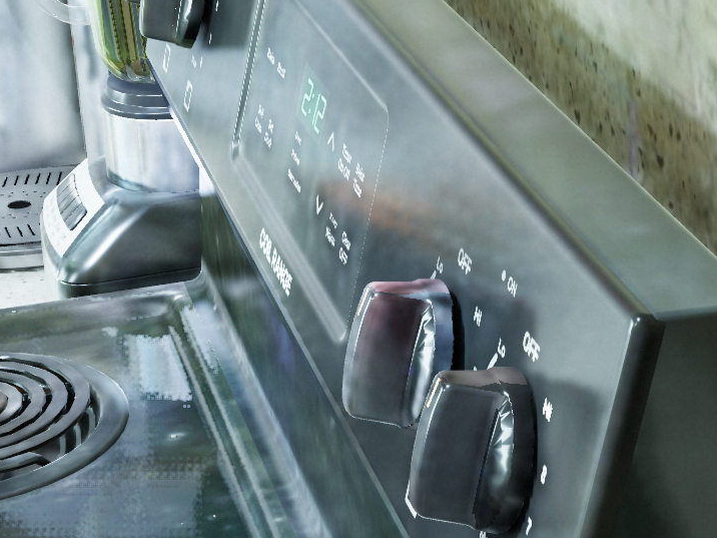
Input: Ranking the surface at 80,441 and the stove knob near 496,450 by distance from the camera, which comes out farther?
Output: The surface at 80,441, by depth.
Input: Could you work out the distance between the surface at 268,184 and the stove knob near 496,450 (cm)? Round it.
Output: Estimated: 37 cm.
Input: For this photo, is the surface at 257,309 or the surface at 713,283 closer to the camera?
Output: The surface at 713,283, it seems.
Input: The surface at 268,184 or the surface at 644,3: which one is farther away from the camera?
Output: The surface at 268,184 is further away.
